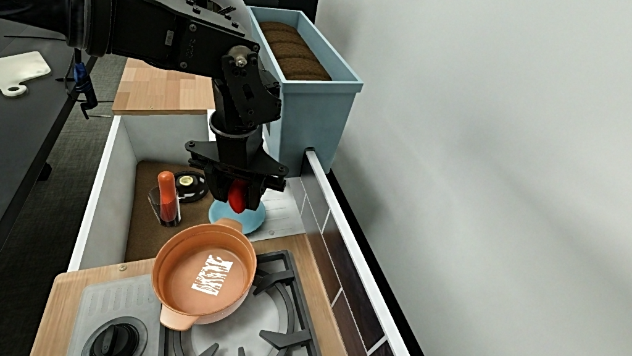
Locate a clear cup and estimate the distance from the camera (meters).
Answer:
(170, 210), 0.475 meters

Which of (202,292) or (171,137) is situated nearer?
(202,292)

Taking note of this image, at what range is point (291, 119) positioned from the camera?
0.315m

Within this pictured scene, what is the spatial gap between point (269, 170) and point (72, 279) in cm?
24.2

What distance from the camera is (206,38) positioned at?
6.35 inches

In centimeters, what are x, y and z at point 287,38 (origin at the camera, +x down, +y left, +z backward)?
(-20.4, 4.2, -40.8)

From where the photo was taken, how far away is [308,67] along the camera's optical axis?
34.8 cm

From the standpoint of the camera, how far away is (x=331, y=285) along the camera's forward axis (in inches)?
12.39

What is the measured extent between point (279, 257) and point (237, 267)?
2.18 inches

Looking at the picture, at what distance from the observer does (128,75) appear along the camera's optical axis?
596 mm

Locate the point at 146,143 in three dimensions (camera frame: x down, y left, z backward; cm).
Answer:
(-7.0, 34.5, -57.1)

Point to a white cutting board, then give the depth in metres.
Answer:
(21, 63), 0.589 metres

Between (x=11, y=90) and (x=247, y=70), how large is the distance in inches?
25.27

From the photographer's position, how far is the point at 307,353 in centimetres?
27.3

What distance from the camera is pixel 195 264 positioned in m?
0.292

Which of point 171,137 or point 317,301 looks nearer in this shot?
point 317,301

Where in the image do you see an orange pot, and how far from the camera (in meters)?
(203, 285), 0.278 meters

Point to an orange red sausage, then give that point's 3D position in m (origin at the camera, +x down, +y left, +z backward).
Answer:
(168, 178), at (0.001, 0.235, -0.447)

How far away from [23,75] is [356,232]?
0.773m

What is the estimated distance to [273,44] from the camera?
0.389m

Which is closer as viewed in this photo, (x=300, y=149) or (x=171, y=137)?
(x=300, y=149)
